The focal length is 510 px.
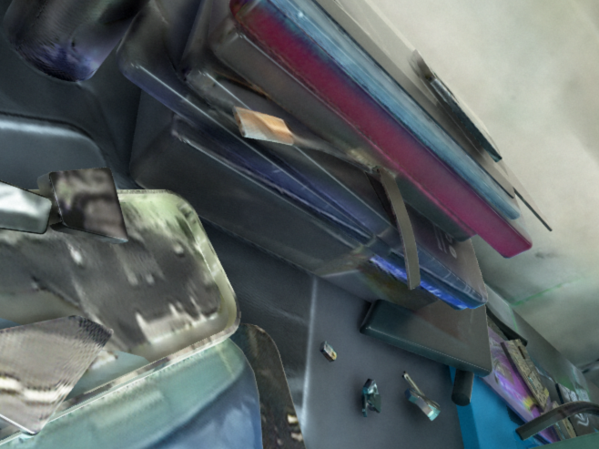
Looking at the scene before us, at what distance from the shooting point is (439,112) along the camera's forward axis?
19.7 cm

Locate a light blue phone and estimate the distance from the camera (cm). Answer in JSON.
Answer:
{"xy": [346, 54], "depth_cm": 15.6}

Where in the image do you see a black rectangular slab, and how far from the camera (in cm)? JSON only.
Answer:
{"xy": [421, 335], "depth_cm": 24.3}

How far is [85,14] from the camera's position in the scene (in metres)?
0.152

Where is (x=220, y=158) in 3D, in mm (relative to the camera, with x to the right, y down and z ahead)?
(-26, -21, 165)

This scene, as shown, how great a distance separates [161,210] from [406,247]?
95 mm

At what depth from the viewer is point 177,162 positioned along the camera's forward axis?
6.44 inches

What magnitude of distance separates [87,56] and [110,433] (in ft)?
0.406

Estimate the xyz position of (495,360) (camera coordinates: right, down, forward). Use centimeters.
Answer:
(11.2, 7.8, 29.4)

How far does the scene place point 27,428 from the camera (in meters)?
0.079

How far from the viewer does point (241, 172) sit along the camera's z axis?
0.559ft

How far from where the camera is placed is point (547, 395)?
31.9 cm

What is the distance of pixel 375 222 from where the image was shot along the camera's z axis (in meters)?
0.195

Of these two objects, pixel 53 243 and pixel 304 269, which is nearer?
pixel 53 243

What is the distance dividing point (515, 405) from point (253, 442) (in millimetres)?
210

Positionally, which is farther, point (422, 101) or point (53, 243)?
point (422, 101)

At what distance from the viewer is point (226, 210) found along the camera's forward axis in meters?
0.184

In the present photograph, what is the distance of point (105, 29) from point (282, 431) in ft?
0.431

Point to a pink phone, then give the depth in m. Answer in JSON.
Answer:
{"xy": [392, 140], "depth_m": 0.183}

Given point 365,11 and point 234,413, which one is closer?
point 234,413
